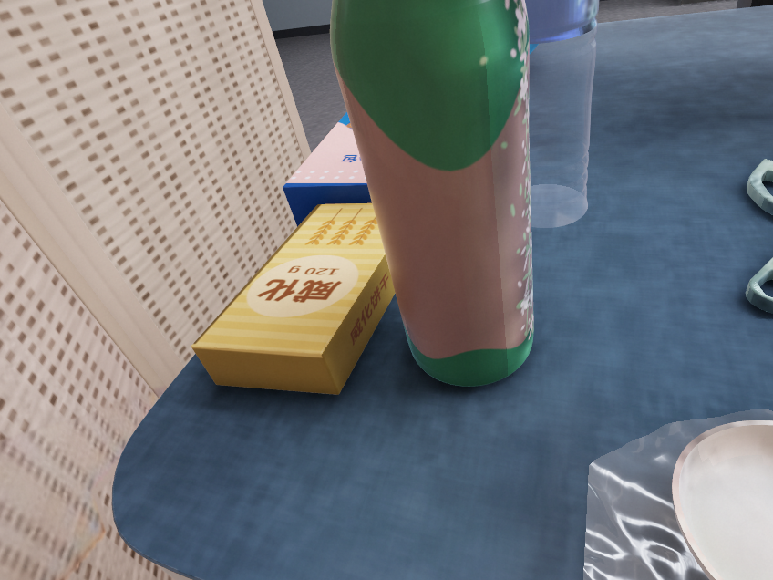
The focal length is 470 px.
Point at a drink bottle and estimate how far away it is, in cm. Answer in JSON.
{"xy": [424, 125], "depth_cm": 13.6}
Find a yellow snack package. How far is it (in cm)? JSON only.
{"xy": [326, 319], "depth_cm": 21.9}
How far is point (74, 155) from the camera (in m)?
0.494
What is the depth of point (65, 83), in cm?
48.2
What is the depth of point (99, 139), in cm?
52.0
